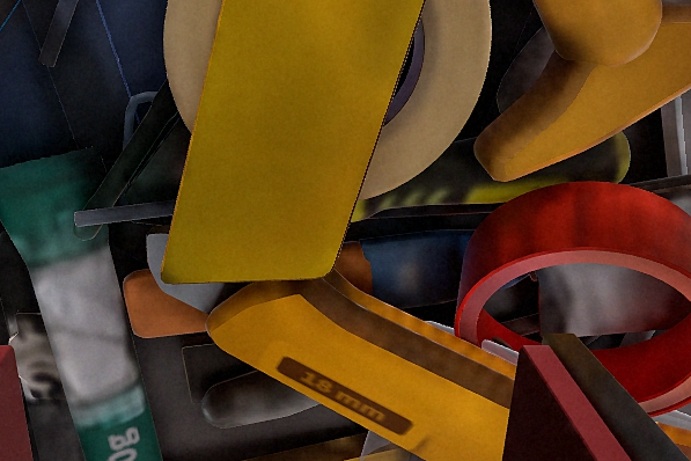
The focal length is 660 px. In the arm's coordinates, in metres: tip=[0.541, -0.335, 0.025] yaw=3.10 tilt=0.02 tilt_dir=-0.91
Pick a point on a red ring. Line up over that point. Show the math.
Red ring: at (590, 224)
Where the gripper would land: (275, 198)
Offset right in the image ≈ 0.077 m
Offset up in the image ≈ -0.008 m
Image right, in the arm's axes = (cos(yaw), sin(yaw)) = (cos(3.10), sin(3.10)) = (-0.999, 0.042)
Image up, in the arm's axes = (-sin(yaw), cos(yaw)) = (-0.042, -0.999)
Move = offset right * image right + offset up * image up = 0.077 * (-0.999, 0.042) + (-0.008) * (-0.042, -0.999) = (-0.077, 0.011) m
Target = tip + move = (0.541, -0.335) + (-0.077, 0.011) = (0.464, -0.324) m
Distance to move = sqrt((-0.077)^2 + 0.011^2) = 0.078 m
Already lined up (within 0.02 m)? 0.078 >= 0.02, so no
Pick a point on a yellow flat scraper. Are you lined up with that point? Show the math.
Yellow flat scraper: at (318, 75)
Where the gripper would land: (275, 198)
Offset right in the image ≈ 0.010 m
Offset up in the image ≈ 0.028 m
Image right, in the arm's axes = (cos(yaw), sin(yaw)) = (cos(3.10), sin(3.10)) = (-0.999, 0.042)
Image up, in the arm's axes = (-sin(yaw), cos(yaw)) = (-0.042, -0.999)
Move = offset right * image right + offset up * image up = 0.010 * (-0.999, 0.042) + 0.028 * (-0.042, -0.999) = (-0.011, -0.028) m
Target = tip + move = (0.541, -0.335) + (-0.011, -0.028) = (0.530, -0.363) m
Distance to move = sqrt((-0.011)^2 + (-0.028)^2) = 0.030 m
Lined up (within 0.02 m)? 0.030 >= 0.02, so no
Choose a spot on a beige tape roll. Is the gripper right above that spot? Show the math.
Beige tape roll: at (458, 38)
Where the gripper would land: (275, 198)
Offset right in the image ≈ 0.041 m
Offset up in the image ≈ 0.037 m
Image right, in the arm's axes = (cos(yaw), sin(yaw)) = (cos(3.10), sin(3.10)) = (-0.999, 0.042)
Image up, in the arm's axes = (-sin(yaw), cos(yaw)) = (-0.042, -0.999)
Move = offset right * image right + offset up * image up = 0.041 * (-0.999, 0.042) + 0.037 * (-0.042, -0.999) = (-0.043, -0.035) m
Target = tip + move = (0.541, -0.335) + (-0.043, -0.035) = (0.498, -0.370) m
Distance to move = sqrt((-0.043)^2 + (-0.035)^2) = 0.055 m
Lined up (within 0.02 m)? 0.055 >= 0.02, so no
